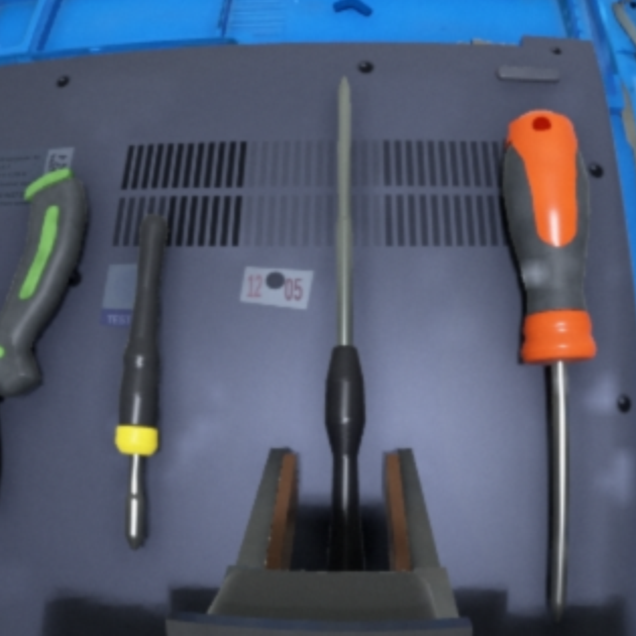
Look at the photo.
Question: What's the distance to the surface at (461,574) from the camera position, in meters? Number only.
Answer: 0.163

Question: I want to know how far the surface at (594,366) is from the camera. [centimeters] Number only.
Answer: 17.4

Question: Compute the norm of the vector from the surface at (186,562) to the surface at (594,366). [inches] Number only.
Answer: 5.5

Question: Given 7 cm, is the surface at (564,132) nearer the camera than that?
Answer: No.

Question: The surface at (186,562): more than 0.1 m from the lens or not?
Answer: Yes.

